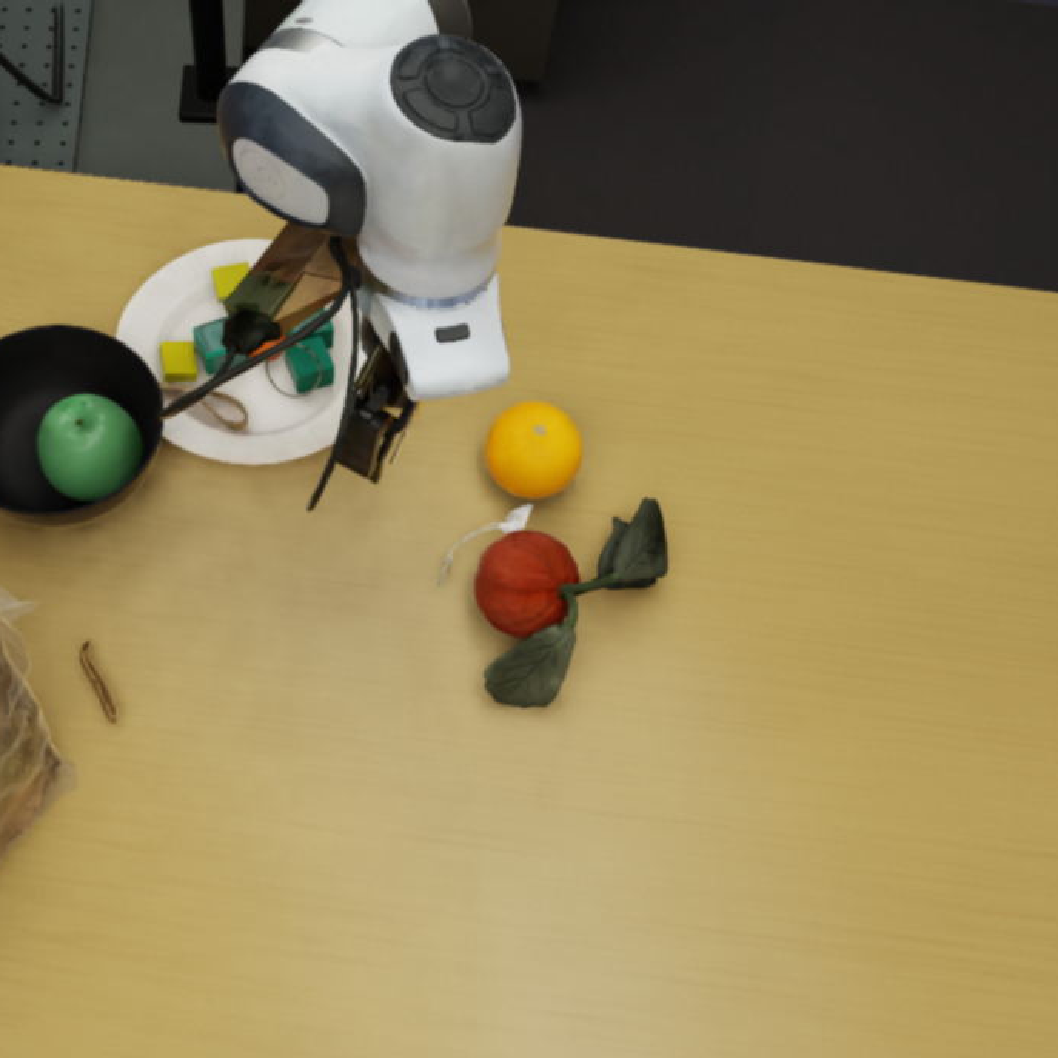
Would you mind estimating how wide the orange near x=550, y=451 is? 7.6 cm
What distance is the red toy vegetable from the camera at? 105.6 cm
